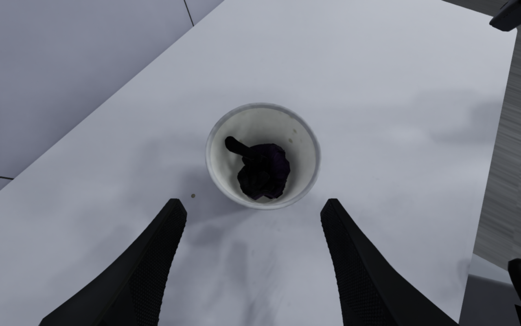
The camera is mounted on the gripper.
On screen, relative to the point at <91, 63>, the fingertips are lower.
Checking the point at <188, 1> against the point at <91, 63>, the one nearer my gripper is the point at <91, 63>.
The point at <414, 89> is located 359 mm from the end effector's fingertips.
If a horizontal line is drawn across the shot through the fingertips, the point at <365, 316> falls below it.
